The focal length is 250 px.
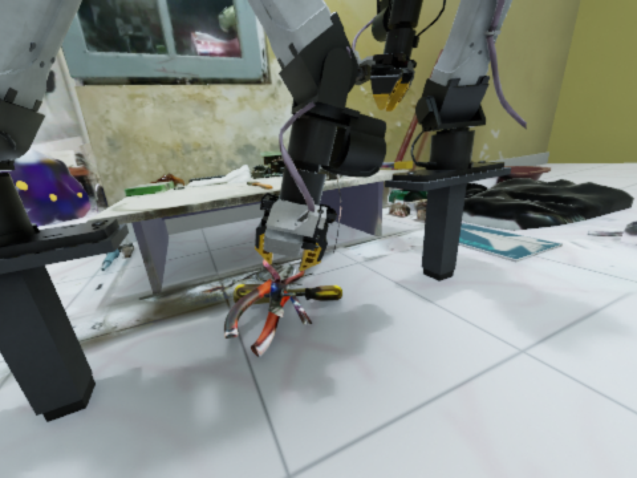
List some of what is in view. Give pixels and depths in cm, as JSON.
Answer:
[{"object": "orange handled pliers", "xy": [254, 295], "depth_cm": 40.1}, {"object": "black bag", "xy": [532, 209], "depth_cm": 78.8}, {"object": "yellow handled screwdriver", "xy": [323, 291], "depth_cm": 44.2}]

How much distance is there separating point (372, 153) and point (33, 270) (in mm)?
403

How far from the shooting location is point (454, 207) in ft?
1.594

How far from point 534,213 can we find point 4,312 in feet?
3.495

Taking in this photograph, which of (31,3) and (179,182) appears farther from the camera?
(179,182)

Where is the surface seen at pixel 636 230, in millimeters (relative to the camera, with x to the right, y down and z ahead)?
(666, -19, 649)

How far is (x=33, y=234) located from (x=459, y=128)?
1.928 feet

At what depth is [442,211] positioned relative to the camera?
1.596 ft

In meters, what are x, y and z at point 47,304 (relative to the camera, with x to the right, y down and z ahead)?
(-0.290, 0.070, 0.223)

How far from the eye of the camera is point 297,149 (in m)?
0.300

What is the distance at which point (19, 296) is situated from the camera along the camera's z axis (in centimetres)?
19.8

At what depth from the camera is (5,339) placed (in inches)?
7.89

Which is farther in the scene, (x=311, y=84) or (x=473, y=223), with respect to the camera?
(x=473, y=223)

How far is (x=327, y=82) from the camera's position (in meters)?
0.272

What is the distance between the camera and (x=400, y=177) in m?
0.446

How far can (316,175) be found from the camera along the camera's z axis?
31.2cm

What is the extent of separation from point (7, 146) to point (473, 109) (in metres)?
0.600

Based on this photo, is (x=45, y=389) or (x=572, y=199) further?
(x=572, y=199)
